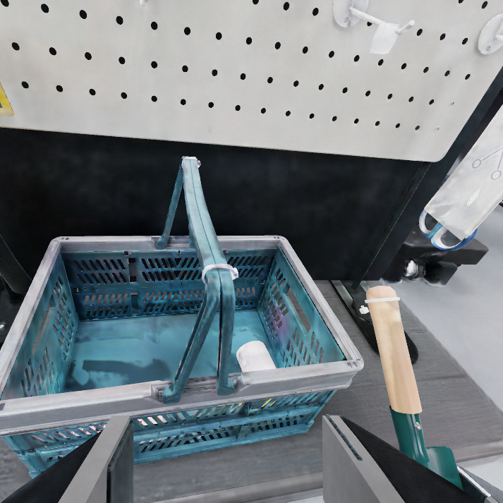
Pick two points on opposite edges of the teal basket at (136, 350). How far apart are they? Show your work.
Actual span ~ 34.5 cm
Edge pixels: (8, 445), (299, 259)
Span in the image = sqrt((299 - 8)**2 + (445 - 259)**2) = 345 px
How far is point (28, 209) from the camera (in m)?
0.37
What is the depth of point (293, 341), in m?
0.35
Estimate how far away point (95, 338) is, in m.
0.39
